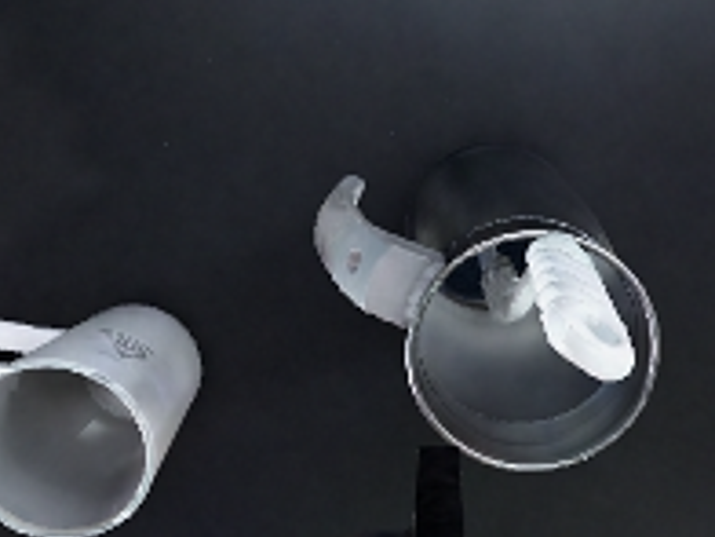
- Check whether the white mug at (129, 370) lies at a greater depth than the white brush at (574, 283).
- yes
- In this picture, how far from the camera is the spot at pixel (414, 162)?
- 21.4 inches
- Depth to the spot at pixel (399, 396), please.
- 22.6 inches
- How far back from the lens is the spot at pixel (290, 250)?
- 22.0 inches
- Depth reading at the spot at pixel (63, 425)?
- 21.4 inches
